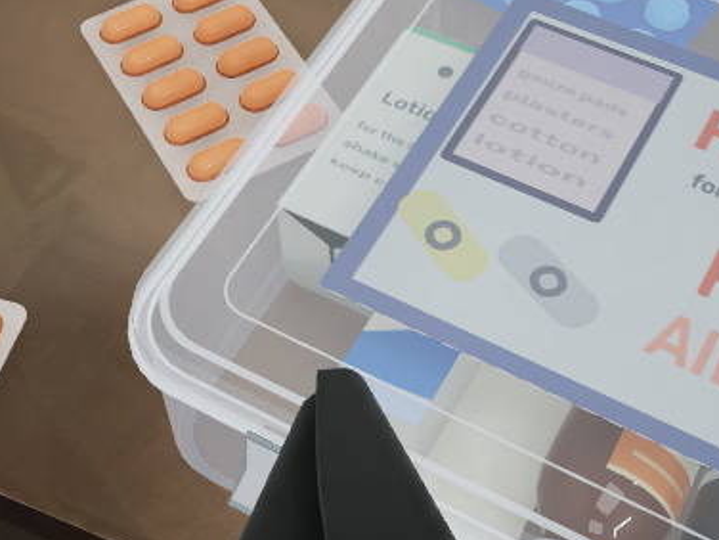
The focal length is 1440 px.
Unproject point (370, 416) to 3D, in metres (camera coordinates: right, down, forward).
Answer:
(0.001, 0.010, 0.099)

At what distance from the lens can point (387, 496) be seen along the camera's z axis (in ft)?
0.28

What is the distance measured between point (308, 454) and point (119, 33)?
1.003 feet

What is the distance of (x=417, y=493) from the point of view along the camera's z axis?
8.7cm

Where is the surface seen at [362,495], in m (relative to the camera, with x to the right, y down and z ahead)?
(0.000, 0.014, 0.087)

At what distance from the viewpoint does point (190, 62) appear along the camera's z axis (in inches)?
15.18

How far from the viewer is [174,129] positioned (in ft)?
1.21

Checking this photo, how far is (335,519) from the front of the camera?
84 mm

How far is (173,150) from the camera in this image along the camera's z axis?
369mm

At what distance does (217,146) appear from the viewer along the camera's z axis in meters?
0.36

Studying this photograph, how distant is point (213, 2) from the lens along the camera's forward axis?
39.7cm

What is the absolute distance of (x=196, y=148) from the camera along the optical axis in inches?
14.53

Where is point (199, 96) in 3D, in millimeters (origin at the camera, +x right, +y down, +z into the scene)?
(-42, -46, 379)
